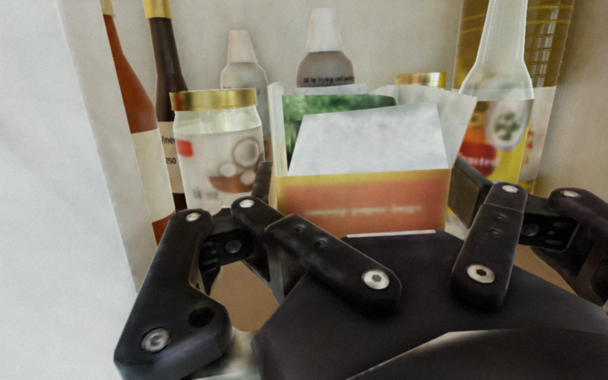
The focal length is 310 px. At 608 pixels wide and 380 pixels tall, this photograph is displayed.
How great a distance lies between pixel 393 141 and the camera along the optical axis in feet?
0.387

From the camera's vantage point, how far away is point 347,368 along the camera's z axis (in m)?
0.061

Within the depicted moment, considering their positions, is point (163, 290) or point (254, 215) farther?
point (254, 215)

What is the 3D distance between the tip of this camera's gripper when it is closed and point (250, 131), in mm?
128

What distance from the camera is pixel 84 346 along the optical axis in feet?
0.377

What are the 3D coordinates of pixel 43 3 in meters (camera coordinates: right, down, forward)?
(-0.065, -0.046, 0.077)

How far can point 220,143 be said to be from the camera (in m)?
0.256

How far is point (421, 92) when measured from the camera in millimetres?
153

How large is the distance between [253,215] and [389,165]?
0.054 m

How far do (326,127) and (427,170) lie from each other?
42 mm

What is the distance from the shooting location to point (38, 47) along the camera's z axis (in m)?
0.080

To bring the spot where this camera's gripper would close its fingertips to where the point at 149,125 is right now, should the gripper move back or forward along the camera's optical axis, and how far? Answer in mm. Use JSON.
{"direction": "forward", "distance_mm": 94}

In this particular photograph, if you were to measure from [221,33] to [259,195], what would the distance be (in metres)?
0.307

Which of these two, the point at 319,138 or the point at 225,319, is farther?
the point at 319,138

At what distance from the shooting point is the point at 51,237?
0.099 meters

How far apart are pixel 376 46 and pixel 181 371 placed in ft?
1.217

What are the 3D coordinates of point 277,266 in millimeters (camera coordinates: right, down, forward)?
(-8, 24, 97)

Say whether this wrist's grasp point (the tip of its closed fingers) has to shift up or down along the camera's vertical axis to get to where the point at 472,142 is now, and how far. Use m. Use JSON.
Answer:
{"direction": "up", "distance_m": 0.022}

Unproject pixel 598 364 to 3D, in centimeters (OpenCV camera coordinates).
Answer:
(3.3, 1.9, 3.4)

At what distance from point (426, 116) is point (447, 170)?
0.022m

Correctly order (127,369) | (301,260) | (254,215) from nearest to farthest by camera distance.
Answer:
1. (127,369)
2. (301,260)
3. (254,215)

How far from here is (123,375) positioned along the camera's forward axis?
62mm

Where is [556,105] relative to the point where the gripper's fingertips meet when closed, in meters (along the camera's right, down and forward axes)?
(0.207, -0.064, 0.114)

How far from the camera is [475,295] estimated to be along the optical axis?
7.0 centimetres

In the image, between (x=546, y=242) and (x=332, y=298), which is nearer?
(x=332, y=298)

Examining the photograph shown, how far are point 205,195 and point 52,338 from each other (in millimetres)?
165

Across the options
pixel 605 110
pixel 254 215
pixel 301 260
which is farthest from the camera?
pixel 605 110
